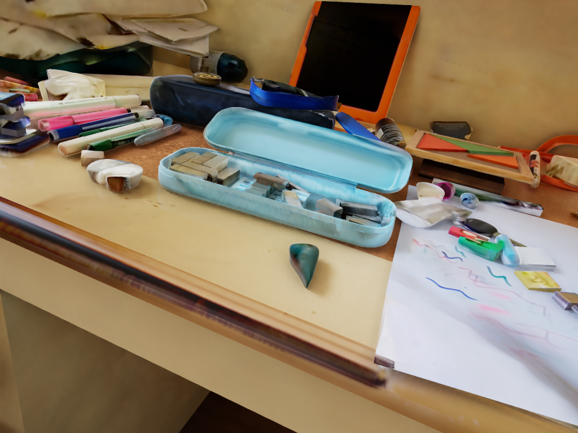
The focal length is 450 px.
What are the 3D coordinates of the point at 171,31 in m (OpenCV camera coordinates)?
(-0.189, -0.300, 0.731)

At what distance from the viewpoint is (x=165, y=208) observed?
1.267ft

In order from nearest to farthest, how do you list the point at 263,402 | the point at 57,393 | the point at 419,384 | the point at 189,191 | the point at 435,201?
the point at 419,384 → the point at 263,402 → the point at 189,191 → the point at 435,201 → the point at 57,393

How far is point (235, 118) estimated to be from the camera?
0.523 m

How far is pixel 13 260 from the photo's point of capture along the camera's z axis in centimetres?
40.0

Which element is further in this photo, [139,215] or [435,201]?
[435,201]

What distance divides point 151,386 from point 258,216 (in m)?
0.557

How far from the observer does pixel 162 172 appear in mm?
409

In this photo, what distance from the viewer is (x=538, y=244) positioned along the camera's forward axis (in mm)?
432

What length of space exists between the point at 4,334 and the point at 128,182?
0.738ft

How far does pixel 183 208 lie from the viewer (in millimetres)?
390

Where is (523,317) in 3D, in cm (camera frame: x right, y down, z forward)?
(16.8, 7.2, 32.3)

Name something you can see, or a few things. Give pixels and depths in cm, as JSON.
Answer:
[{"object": "blue lanyard", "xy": [271, 89], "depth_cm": 57.7}, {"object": "white marker", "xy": [112, 100], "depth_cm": 54.1}, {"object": "yellow rectangular block", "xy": [547, 285], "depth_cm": 36.1}]

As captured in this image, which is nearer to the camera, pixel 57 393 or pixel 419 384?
pixel 419 384

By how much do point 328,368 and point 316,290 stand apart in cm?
6.0

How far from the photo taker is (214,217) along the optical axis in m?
0.385

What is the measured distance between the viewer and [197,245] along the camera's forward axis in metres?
0.343

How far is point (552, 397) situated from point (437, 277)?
0.114 meters
